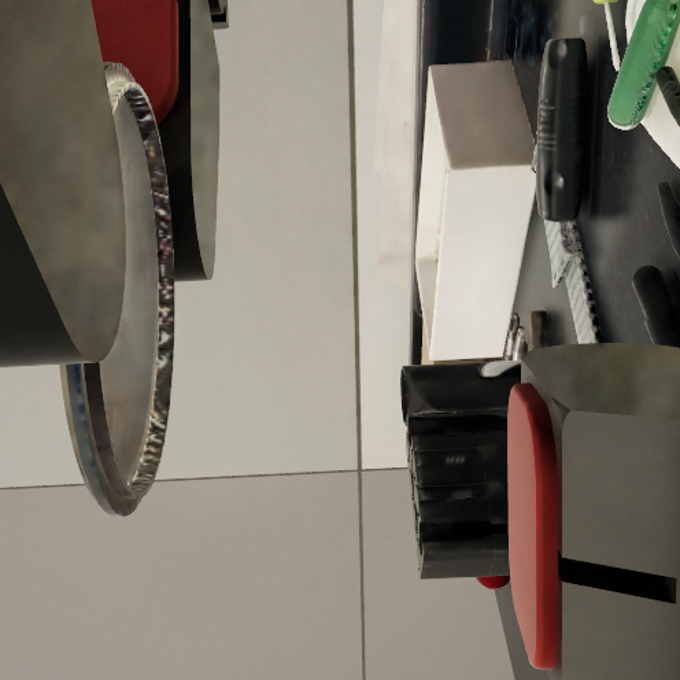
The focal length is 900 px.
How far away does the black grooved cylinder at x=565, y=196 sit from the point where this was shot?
Looks like 15.8 inches.
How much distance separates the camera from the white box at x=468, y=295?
The depth is 21.9 inches.
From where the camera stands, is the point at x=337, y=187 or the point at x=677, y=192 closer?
The point at x=677, y=192, I think.
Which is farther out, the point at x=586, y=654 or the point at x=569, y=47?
I think the point at x=569, y=47.
